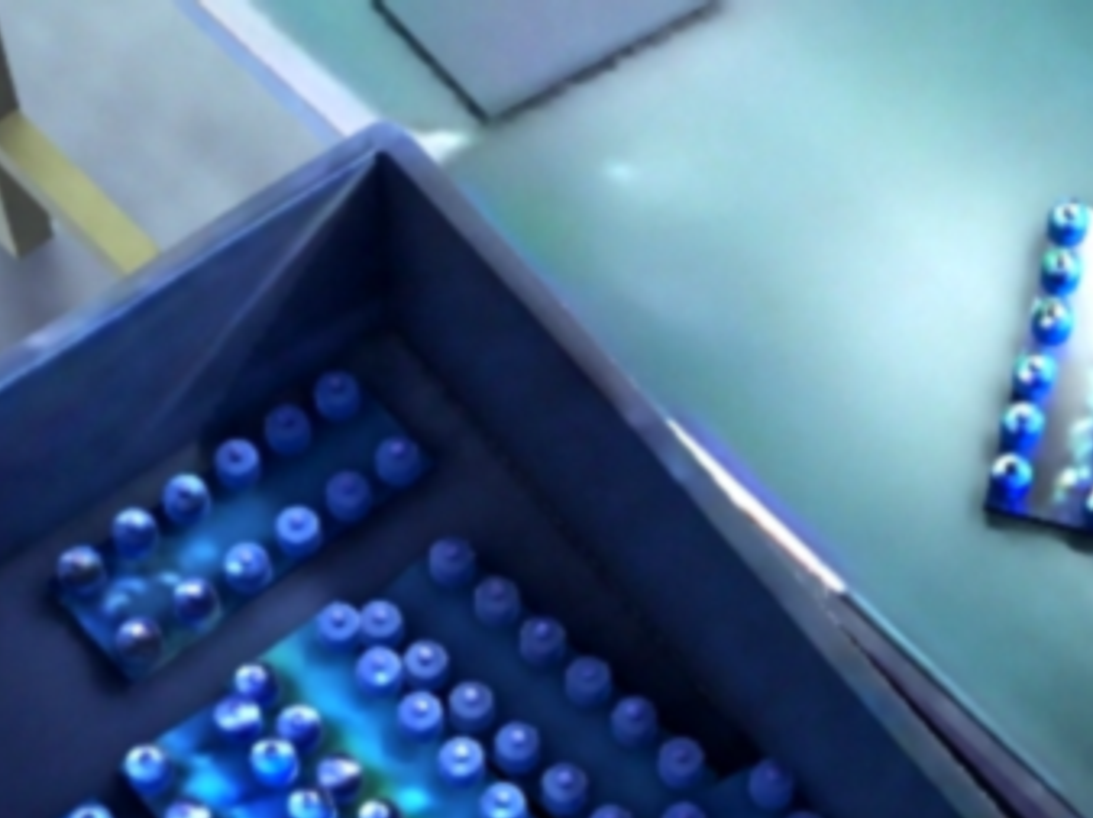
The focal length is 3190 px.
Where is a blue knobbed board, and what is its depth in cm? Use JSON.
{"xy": [282, 502], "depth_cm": 143.5}
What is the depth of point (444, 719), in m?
1.40
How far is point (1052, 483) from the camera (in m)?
1.47
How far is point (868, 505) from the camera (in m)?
1.47
